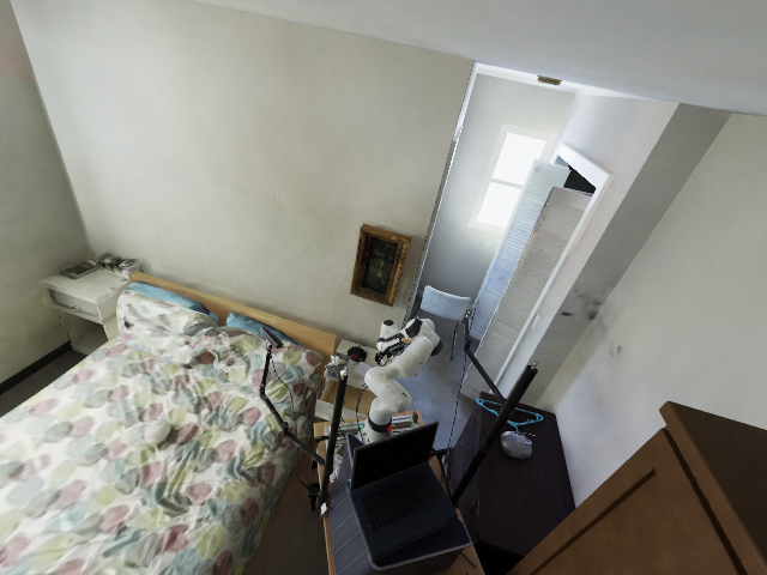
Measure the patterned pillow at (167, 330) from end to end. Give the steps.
Physical size ~ 67.1 cm
Endpoints: (116, 313), (203, 343)
Size in pixels = sqrt((203 - 116)**2 + (343 - 313)**2) = 92 px
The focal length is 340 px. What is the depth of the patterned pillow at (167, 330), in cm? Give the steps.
Depth = focal length * physical size / size in pixels = 340 * 67.1 / 92 = 248.0 cm
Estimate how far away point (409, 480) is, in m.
1.353
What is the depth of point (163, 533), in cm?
155.1
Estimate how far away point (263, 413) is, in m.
2.170
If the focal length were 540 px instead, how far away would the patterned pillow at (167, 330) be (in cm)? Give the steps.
Depth = focal length * physical size / size in pixels = 540 * 67.1 / 92 = 393.8 cm
